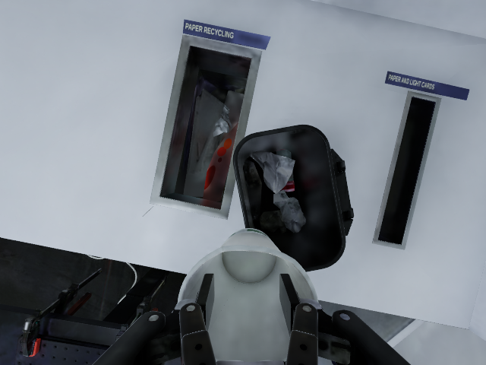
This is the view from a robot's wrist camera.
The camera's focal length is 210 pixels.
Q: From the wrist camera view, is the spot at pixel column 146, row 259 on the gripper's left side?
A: Yes
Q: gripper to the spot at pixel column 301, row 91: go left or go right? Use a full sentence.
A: To center on the spot at pixel column 301, row 91, the arm must translate right.
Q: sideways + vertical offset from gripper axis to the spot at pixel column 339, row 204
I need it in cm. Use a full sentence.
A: The in-plane displacement from the gripper axis to the spot at pixel column 339, row 204 amounts to 12.1 centimetres to the right and 4.1 centimetres up.
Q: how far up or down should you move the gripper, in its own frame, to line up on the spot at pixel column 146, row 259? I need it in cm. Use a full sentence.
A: For the arm to point straight at the spot at pixel column 146, row 259, its up/down shift in the gripper's own frame is 10.7 centimetres down.
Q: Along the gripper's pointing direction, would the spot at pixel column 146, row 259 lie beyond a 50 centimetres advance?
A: No
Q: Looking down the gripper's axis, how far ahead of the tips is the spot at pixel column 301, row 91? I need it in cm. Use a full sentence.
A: Along the tool axis, the spot at pixel column 301, row 91 sits beyond the tool tip by 28.9 centimetres.
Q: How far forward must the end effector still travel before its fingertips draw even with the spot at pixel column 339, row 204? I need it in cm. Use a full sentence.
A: The fingertips would draw even with the spot at pixel column 339, row 204 after a forward move of 11.3 centimetres.
